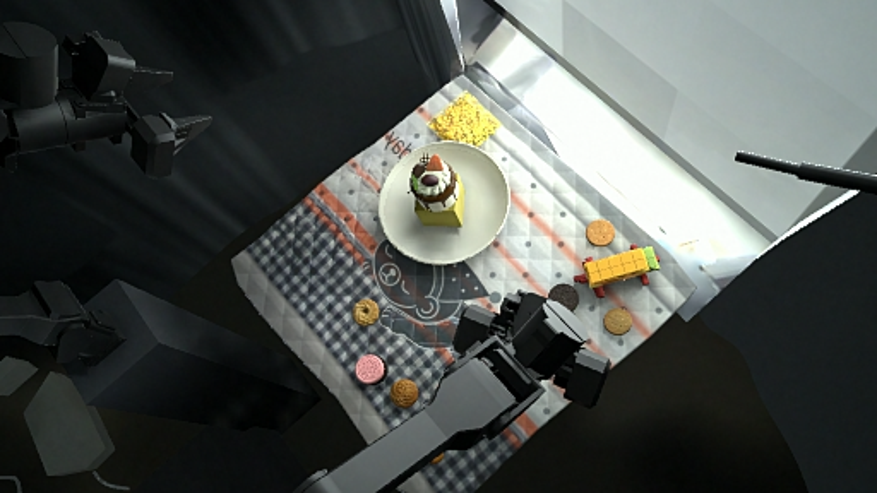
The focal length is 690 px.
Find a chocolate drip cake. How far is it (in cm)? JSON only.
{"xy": [439, 178], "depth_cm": 91.7}
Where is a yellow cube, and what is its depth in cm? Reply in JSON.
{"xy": [453, 213], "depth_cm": 96.3}
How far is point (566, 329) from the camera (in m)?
0.69
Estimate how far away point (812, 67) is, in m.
0.65
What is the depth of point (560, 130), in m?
1.07
